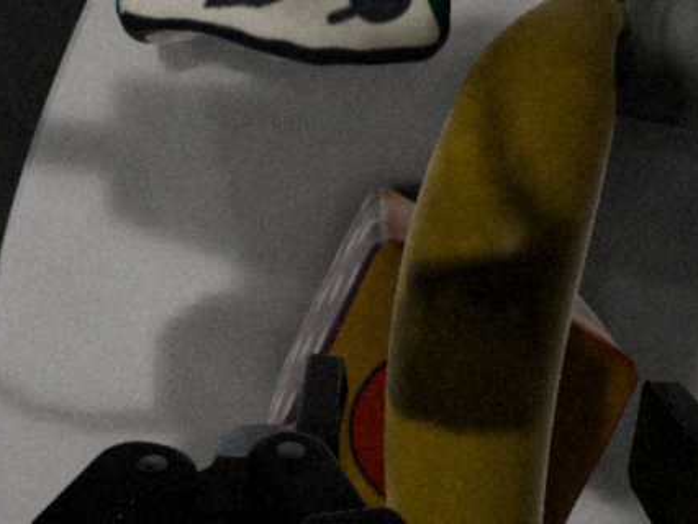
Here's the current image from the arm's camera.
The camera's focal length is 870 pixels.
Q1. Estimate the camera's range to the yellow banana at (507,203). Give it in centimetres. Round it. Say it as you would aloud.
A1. Seventeen centimetres.

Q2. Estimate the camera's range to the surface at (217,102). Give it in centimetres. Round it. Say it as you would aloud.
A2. Twenty-eight centimetres.

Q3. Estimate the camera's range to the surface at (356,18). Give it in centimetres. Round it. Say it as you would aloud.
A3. Nineteen centimetres.

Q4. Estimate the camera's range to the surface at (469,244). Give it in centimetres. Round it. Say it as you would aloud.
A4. Seventeen centimetres.

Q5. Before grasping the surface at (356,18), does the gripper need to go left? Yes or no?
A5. Yes.

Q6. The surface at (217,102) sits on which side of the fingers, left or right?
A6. Left.

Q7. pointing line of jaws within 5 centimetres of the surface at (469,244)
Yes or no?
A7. Yes.

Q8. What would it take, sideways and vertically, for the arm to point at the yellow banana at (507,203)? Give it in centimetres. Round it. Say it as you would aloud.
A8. Zero centimetres to the right and four centimetres up.

